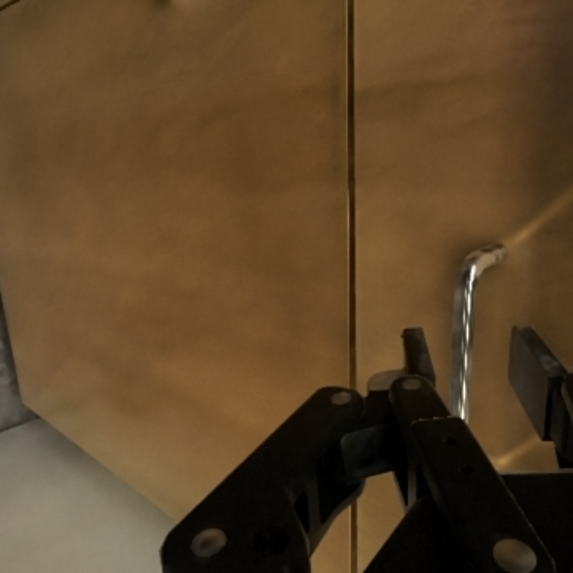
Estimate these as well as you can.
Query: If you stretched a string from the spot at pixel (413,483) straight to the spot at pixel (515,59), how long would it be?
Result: It's about 15.5cm.
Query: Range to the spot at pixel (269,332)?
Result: Estimated at 30.9cm.
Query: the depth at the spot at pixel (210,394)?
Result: Somewhere near 37.3cm.
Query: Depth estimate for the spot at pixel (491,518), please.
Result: About 7.2cm from the camera.
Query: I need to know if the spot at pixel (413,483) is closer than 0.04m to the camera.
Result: no
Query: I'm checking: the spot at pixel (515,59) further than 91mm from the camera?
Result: yes
